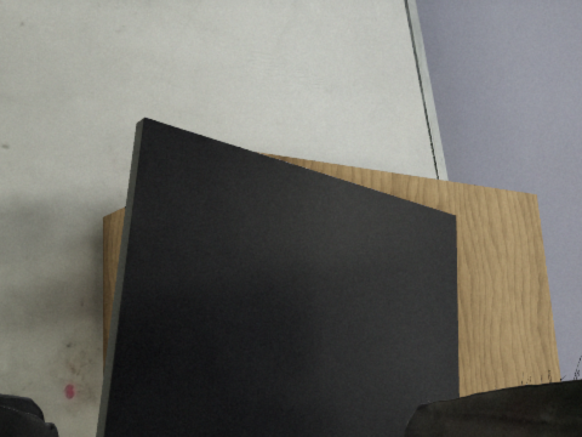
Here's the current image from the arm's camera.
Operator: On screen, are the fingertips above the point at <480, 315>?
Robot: No.
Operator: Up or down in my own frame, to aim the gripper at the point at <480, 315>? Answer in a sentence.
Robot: In the tool frame, pointing straight at the point at <480, 315> requires the gripper to move down.
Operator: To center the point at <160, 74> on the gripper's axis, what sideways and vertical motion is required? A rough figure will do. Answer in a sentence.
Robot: Go 4 cm to the left and 3 cm up.
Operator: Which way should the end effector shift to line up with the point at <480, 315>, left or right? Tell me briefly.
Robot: Right, I think.
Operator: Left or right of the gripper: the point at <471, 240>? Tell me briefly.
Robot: Hmm, right.
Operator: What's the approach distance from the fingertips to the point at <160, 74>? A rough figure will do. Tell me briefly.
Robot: About 20 cm.
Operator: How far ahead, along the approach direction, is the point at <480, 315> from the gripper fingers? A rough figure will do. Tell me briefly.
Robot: Approximately 10 cm.
